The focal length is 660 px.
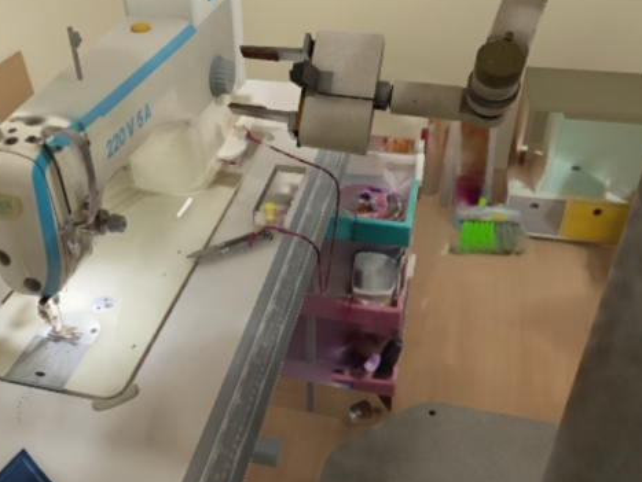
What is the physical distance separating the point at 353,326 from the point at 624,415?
0.996 metres

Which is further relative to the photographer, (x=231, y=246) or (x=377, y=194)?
(x=377, y=194)

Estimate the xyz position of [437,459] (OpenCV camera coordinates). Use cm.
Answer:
(16.1, 30.5, 96.5)

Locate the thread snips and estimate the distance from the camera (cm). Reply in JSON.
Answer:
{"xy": [206, 251], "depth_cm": 75.1}

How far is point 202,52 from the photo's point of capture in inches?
30.79

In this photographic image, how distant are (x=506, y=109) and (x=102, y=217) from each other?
1.527 feet

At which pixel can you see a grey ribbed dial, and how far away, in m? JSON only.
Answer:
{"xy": [226, 80], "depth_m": 0.823}

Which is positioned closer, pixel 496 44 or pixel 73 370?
pixel 73 370

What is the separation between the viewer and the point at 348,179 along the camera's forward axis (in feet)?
4.384

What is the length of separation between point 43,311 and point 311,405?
93.5 cm

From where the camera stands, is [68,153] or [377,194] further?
[377,194]

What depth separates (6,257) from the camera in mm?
548

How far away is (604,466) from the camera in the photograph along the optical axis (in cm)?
54.5

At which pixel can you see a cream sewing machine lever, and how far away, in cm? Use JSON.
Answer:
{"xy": [245, 125], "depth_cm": 87.5}

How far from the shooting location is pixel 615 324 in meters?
0.497

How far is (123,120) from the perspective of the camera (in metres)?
0.616

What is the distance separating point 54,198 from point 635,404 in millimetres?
466

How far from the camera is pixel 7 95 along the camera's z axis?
1.074 m

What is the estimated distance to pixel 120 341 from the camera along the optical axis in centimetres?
64.1

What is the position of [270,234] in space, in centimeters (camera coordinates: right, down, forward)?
(-6.1, -0.9, 77.3)
